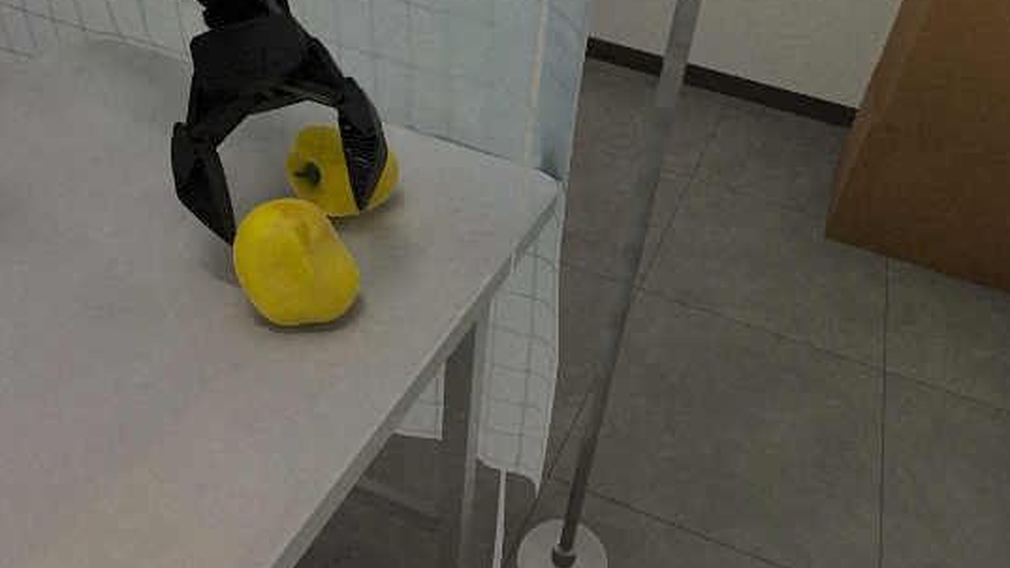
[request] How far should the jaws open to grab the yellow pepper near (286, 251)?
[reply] 0.073m
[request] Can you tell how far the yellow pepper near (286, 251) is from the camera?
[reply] 0.517m
